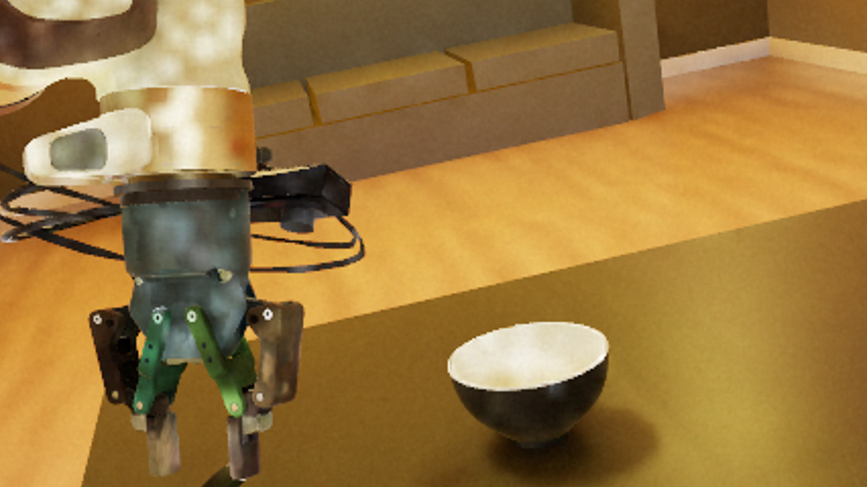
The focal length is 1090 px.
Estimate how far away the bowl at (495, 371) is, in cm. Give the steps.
Real size ≈ 10.3 cm
Edges: (453, 385), (603, 385)
Apparent size = 603 − 453 = 150 px
Depth = focal length × real size / apparent size = 1090 × 10.3 / 150 = 74.8 cm
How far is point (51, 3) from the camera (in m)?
0.547
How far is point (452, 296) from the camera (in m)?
1.117
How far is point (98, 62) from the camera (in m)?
0.583
